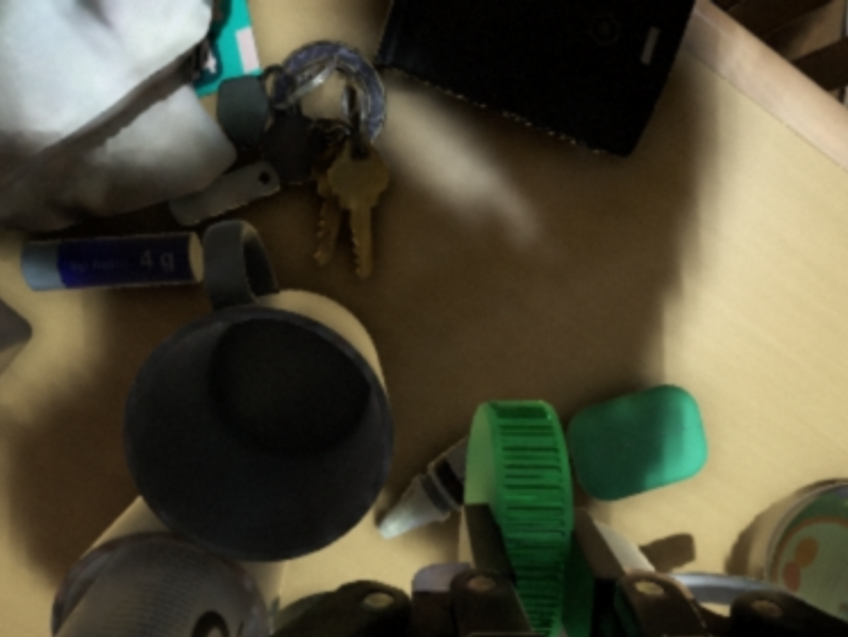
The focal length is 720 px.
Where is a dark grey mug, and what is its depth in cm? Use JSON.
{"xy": [276, 435], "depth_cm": 32.4}
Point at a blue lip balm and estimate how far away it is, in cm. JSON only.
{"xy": [64, 267], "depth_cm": 28.8}
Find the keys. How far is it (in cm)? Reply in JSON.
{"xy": [283, 144], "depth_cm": 29.2}
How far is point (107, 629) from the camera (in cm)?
21.2
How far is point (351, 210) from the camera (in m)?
0.295
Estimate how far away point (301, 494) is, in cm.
28.6
